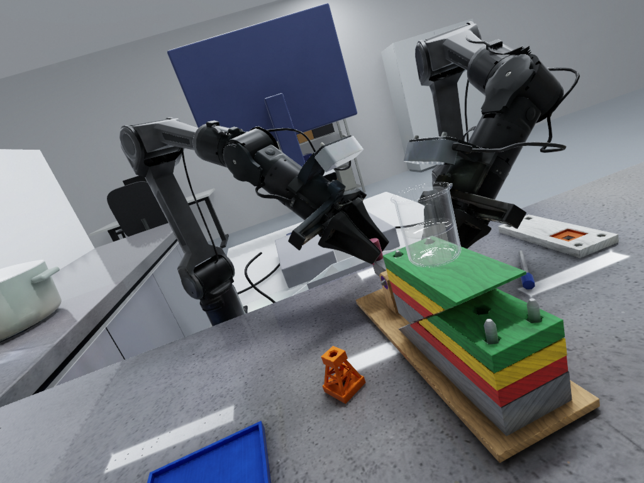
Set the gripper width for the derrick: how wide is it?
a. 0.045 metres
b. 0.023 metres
a
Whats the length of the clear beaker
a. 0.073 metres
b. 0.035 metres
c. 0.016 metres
a
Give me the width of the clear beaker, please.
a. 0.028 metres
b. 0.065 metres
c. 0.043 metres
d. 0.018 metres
c
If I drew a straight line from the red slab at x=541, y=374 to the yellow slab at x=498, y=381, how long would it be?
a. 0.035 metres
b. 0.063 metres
a
